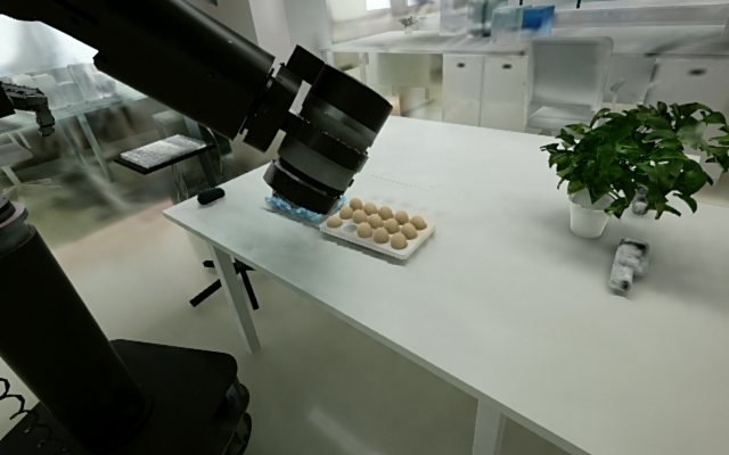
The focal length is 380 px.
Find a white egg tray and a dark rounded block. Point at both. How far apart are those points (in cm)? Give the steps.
White egg tray: pixel (385, 248), depth ≈ 95.5 cm
Dark rounded block: pixel (211, 196), depth ≈ 130.7 cm
Difference across the image ≈ 60.0 cm
Depth difference = 130.7 - 95.5 = 35.2 cm
Total distance = √(difference across the image² + depth difference²) = √(60.0² + 35.2²) = 69.6 cm
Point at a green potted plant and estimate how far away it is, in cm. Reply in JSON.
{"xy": [615, 139], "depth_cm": 80.9}
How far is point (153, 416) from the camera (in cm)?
101.8
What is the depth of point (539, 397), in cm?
61.7
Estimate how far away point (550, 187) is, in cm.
120.7
